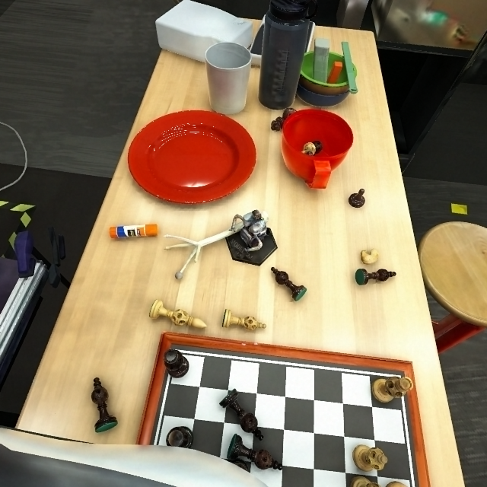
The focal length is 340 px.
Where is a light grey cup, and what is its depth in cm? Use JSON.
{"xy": [236, 66], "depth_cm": 77.2}
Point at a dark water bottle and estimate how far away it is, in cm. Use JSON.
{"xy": [281, 39], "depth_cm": 66.2}
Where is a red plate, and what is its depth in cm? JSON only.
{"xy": [212, 158], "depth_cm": 70.9}
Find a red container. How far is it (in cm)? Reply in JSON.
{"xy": [326, 132], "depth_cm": 72.0}
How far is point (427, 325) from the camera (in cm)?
55.0
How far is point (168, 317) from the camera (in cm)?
52.1
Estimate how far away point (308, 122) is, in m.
0.714
